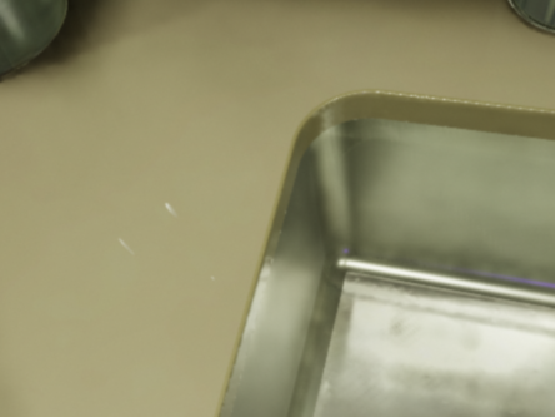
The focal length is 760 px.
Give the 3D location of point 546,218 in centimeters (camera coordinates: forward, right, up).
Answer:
(44.0, 14.9, -0.6)

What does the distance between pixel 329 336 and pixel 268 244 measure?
7.17 inches

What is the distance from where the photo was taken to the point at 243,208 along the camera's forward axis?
1.109ft

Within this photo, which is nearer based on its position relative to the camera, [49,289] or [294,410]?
[49,289]

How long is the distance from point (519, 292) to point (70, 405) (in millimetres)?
310

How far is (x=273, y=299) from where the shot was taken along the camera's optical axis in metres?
0.38

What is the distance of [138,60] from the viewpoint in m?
0.39

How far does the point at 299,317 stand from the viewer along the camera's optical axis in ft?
1.49

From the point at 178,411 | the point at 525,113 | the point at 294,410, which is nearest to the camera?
the point at 178,411

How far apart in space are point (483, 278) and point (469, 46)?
0.599 ft

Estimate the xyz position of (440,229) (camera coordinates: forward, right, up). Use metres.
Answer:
(0.475, 0.099, -0.013)

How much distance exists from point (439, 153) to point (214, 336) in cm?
17.4

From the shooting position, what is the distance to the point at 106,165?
0.36 m

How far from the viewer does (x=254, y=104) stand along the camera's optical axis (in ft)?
1.20

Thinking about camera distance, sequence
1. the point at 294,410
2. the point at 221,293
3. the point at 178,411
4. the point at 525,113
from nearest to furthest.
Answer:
1. the point at 178,411
2. the point at 221,293
3. the point at 525,113
4. the point at 294,410

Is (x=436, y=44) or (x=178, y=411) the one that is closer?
(x=178, y=411)

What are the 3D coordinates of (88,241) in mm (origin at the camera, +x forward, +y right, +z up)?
(337, -85, -14)

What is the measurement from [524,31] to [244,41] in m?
0.13

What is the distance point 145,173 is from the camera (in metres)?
0.35

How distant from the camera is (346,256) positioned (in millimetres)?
519

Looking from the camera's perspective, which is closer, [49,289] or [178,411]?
[178,411]

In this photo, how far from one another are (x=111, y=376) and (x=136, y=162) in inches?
4.10

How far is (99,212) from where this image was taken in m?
0.34
